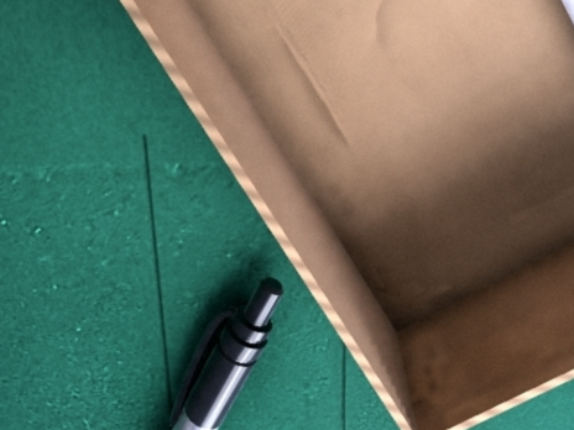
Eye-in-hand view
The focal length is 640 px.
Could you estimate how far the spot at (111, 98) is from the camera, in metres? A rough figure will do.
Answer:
0.16 m
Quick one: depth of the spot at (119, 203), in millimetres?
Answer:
169 mm
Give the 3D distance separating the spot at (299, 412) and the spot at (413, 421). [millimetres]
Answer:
54 mm
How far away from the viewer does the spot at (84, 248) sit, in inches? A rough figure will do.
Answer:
7 in
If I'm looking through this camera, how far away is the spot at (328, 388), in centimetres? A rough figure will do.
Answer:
19 cm
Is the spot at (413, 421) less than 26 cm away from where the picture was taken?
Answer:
Yes
